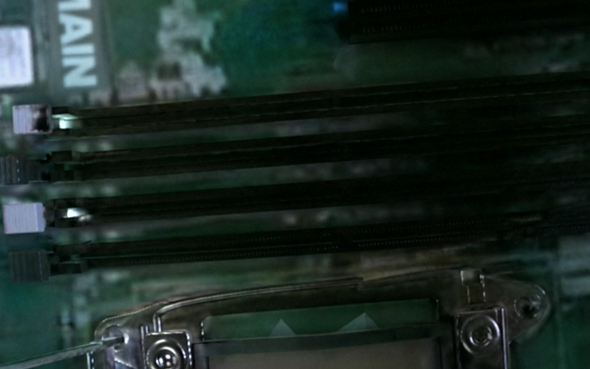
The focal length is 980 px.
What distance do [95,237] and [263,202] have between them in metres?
0.040

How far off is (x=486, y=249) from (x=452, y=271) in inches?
0.43

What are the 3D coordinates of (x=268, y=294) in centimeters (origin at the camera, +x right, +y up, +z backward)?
(-0.6, -2.5, -22.0)

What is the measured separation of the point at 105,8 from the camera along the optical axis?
227 millimetres

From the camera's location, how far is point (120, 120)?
224 millimetres

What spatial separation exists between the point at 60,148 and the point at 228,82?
4.2 centimetres

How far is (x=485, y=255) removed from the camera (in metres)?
0.224

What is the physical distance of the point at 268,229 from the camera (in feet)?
0.738

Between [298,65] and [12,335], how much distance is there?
0.090m

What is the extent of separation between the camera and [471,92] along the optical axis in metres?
0.222

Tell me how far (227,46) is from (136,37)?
0.021 m

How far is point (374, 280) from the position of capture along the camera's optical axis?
0.220m

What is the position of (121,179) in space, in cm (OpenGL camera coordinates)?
(-4.0, 0.1, -22.6)

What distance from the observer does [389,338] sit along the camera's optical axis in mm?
221

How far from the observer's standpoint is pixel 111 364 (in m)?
0.212

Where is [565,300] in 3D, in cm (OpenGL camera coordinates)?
(6.2, -2.7, -22.4)

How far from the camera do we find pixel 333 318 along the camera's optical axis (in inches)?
8.84

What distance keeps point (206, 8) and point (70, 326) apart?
80 mm
